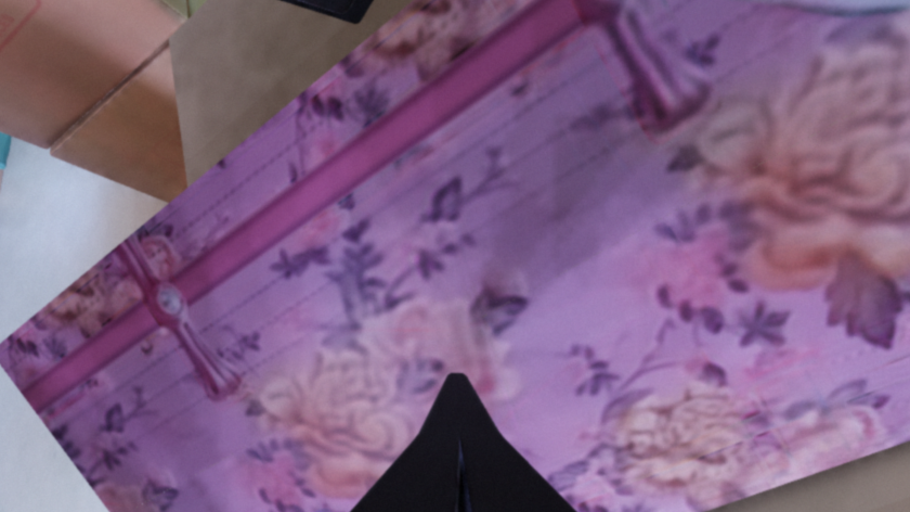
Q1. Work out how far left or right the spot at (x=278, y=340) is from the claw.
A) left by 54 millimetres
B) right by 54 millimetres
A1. A

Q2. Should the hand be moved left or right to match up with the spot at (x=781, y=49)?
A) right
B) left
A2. A

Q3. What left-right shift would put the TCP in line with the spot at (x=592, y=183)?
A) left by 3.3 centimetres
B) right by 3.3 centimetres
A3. B

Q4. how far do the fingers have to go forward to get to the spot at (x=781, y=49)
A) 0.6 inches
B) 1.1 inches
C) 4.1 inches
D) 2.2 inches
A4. A

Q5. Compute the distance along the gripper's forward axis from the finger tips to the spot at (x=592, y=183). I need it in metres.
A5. 0.015 metres

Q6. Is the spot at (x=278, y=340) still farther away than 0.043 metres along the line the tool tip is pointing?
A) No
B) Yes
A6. A

